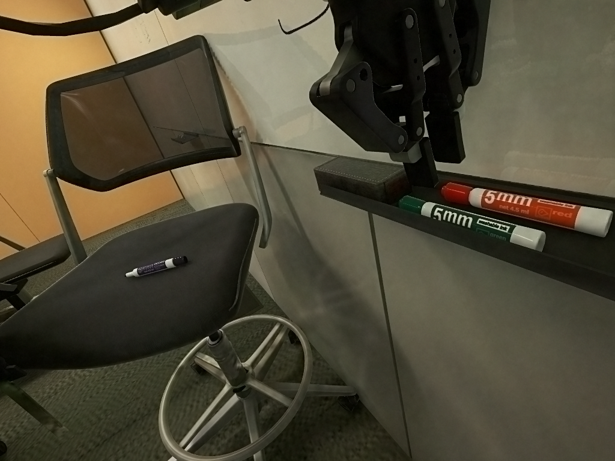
Prompt: Need the closer of the purple marker seen at (158, 265) and the green marker seen at (511, 229) to the camera.
Response: green marker

Prompt: Report the depth value at the red marker seen at (580, 213). (in centimetres)
Response: 20.0

Prompt: Determine the distance from the red marker seen at (580, 213) to the purple marker seen at (158, 265). (in centimetres)
Response: 63.5

Prompt: Which of the black office chair seen at (175, 310) and pixel (121, 250) is at the greater distance from the camera?
Response: pixel (121, 250)

Prompt: Give the depth of pixel (359, 8) relative to the camera. (in centimetres)
Response: 13.7

Prompt: Range to pixel (396, 40)? (in centimetres)
Response: 15.1

Prompt: Estimate how far from the lens pixel (298, 197) is. (in centimetres)
Response: 66.9

Prompt: Work out how far pixel (109, 422) is from the camera's viewpoint. (in centimetres)
Response: 120.7

